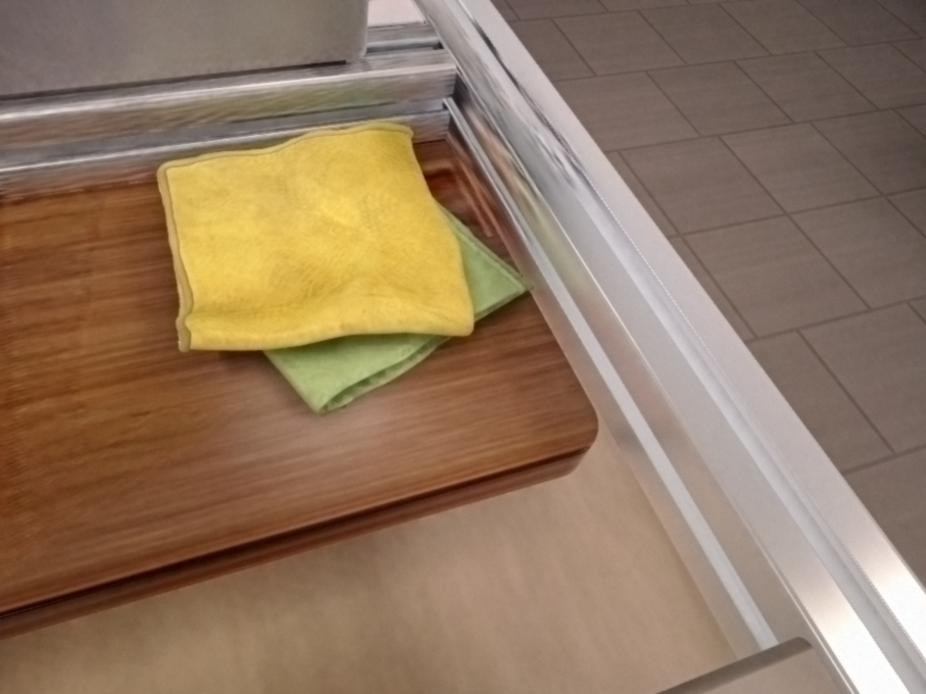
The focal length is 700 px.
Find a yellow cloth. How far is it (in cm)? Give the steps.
Location: (369, 268)
Opposite edges: (173, 260), (449, 225)
Size in pixels = √((449 − 173)² + (260 − 225)²) = 278 px
Actual size ≈ 10.1 cm
Distance = focal length × actual size ÷ size in pixels = 700 × 10.1 ÷ 278 = 25.4 cm
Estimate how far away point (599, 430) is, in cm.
40.3
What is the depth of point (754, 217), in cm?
166.7
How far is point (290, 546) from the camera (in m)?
0.221
